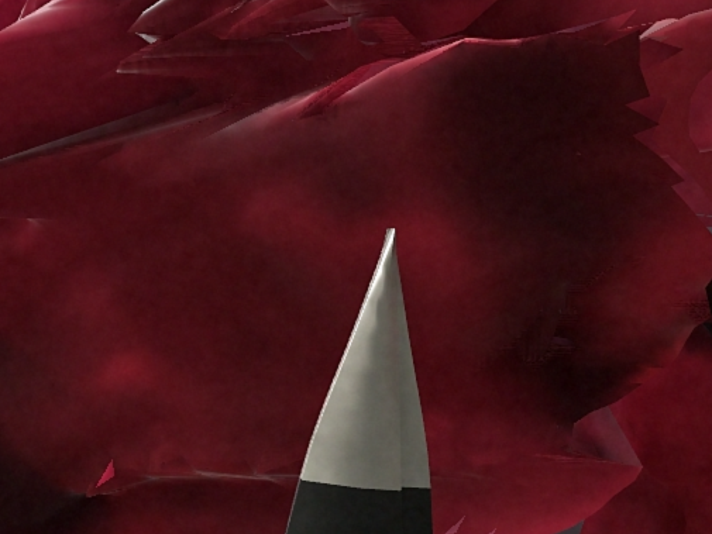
Question: Is the point at <191, 337> less than 7 cm away from where the picture was taken? Return a boolean.
Answer: False

Question: quick check: the point at <391, 85> or the point at <322, 288> closer to cam?
Answer: The point at <391, 85>.

Question: From the camera's point of view, is the point at <365, 371> more than 14 cm away? Return a boolean.
Answer: False

